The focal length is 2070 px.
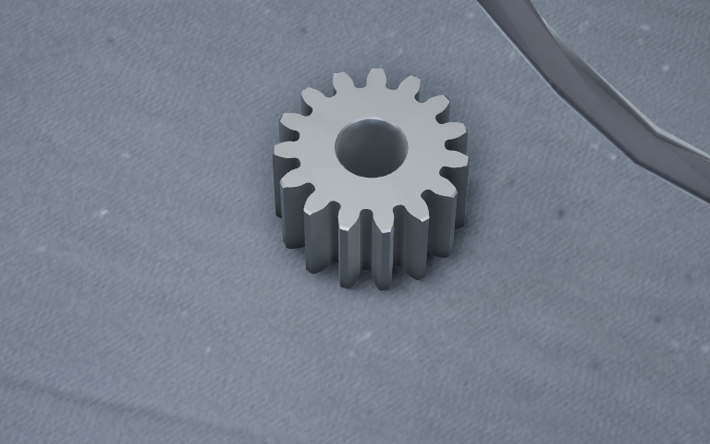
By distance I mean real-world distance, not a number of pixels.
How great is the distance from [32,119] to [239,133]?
0.048m

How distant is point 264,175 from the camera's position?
0.468 m

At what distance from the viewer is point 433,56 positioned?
1.594ft

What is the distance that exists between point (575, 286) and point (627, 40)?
69mm

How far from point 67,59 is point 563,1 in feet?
0.390

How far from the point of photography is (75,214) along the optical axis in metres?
0.463

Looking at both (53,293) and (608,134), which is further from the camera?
(53,293)

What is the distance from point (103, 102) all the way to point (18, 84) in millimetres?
21

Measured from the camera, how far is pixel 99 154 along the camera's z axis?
18.56 inches

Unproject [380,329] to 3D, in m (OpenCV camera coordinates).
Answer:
(0.005, 0.023, 0.448)

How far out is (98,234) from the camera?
1.510 feet

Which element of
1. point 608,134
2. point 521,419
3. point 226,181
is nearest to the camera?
point 608,134

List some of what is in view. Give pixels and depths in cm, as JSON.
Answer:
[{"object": "gear", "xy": [382, 168], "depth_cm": 46.2}]

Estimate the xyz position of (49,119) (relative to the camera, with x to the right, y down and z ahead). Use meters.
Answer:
(-0.070, -0.024, 0.476)

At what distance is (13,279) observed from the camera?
454 mm

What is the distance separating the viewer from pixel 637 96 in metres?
0.480

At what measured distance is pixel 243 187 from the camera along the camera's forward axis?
467 millimetres

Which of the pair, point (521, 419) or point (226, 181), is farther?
point (226, 181)
